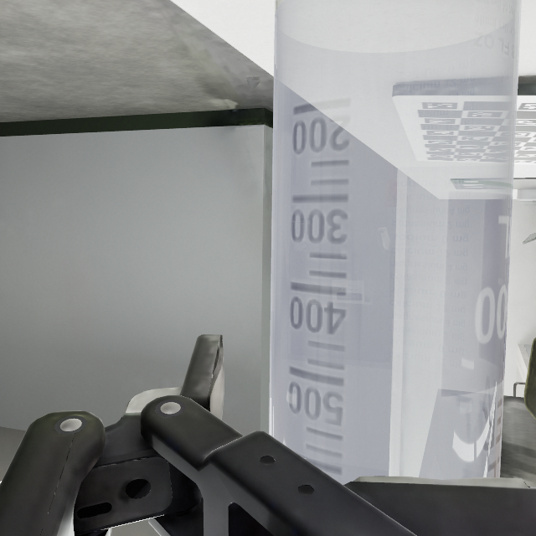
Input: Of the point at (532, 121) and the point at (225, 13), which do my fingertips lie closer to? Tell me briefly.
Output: Looks like the point at (225, 13).
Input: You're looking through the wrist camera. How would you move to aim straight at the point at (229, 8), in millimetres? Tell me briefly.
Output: Shift it 45mm left and 105mm up.
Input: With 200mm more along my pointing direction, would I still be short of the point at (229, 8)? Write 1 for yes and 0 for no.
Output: 0
